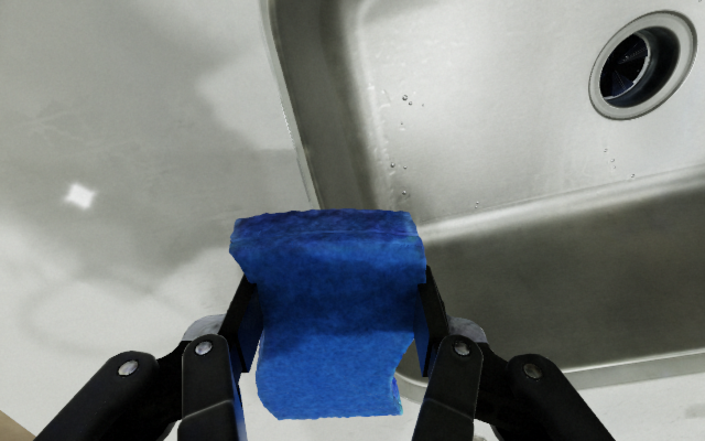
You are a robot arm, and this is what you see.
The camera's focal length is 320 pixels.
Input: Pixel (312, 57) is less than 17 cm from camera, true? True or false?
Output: False.
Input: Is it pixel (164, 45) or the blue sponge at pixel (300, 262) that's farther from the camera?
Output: pixel (164, 45)
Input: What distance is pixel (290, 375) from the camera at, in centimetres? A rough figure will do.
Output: 14
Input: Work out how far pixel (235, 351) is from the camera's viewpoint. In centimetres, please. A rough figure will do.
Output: 10
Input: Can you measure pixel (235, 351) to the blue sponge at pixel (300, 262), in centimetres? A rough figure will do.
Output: 3
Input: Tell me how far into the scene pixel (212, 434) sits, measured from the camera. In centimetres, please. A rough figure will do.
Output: 7
